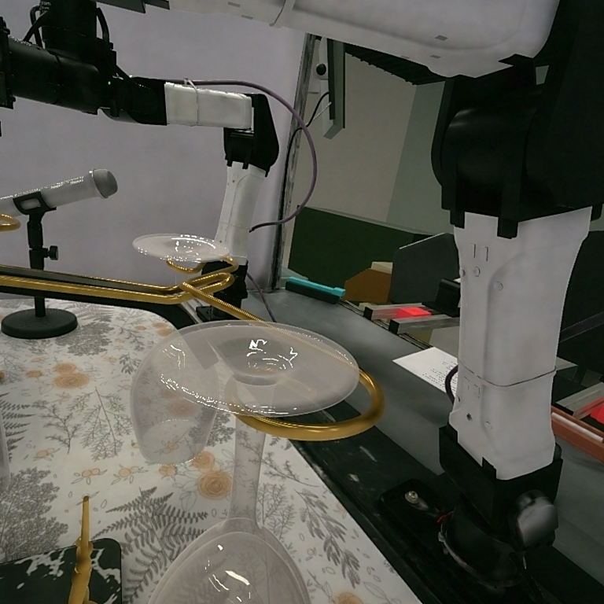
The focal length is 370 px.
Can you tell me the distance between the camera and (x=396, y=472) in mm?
469

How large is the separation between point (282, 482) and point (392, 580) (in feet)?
0.47

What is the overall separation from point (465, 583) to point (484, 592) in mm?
15

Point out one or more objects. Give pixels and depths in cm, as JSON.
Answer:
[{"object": "wine glass", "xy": [248, 357], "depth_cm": 12.6}, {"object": "black round stand", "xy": [22, 328], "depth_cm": 62.7}]

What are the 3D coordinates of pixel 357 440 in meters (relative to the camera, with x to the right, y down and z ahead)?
(0.078, 0.194, 0.518)

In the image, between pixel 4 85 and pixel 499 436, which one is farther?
pixel 4 85

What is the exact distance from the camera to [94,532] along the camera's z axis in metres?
0.33

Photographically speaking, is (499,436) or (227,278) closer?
(227,278)

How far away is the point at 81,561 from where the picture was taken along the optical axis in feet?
0.71

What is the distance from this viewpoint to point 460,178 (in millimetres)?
235

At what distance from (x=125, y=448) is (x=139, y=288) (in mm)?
324

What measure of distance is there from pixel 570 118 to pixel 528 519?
26.9 centimetres

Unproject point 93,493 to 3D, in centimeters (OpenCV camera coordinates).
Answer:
(-20.8, 19.1, 36.8)

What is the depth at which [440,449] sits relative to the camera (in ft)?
1.10

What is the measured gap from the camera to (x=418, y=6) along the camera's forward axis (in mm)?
158

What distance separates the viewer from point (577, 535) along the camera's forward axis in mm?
422

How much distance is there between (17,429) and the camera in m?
0.43

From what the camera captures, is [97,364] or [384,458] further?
[97,364]
